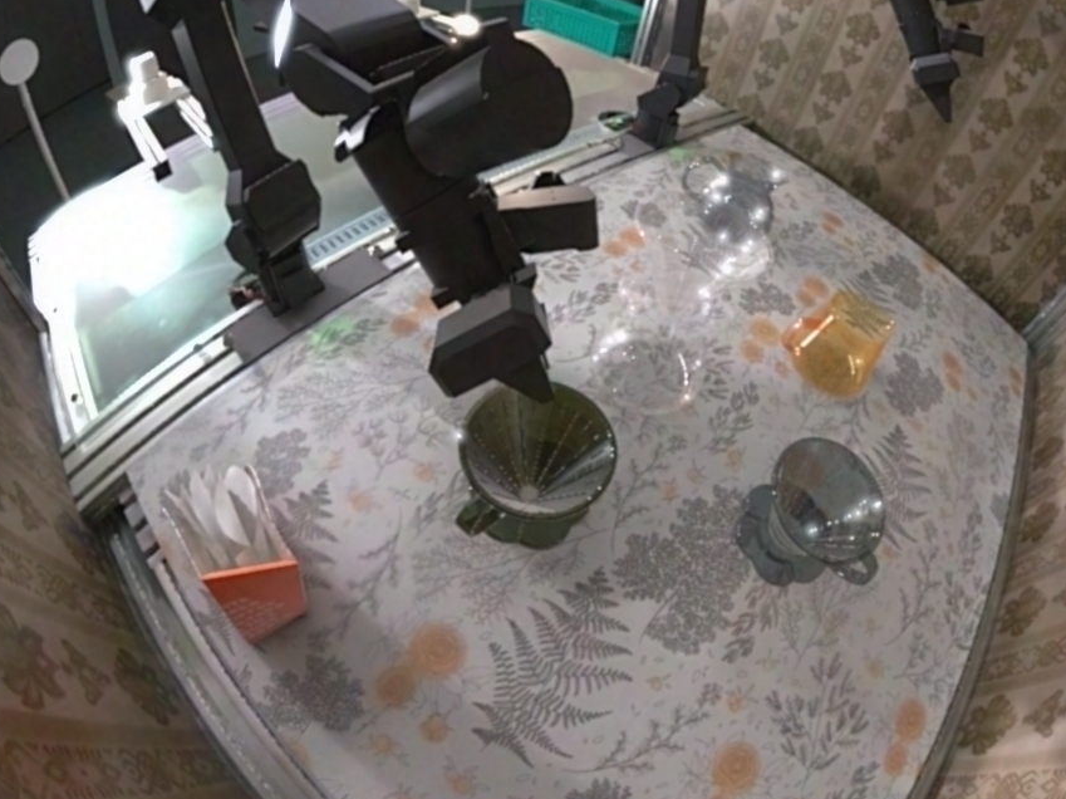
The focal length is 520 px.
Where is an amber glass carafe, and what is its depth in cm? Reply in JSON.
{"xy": [849, 342], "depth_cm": 46.7}
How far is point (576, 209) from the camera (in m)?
0.277
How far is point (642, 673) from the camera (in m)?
0.348
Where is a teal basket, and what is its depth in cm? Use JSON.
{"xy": [615, 32], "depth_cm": 93.3}
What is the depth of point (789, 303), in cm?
60.1
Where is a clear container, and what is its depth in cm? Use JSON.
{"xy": [687, 295], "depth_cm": 36.6}
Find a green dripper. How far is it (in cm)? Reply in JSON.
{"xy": [514, 442], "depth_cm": 38.6}
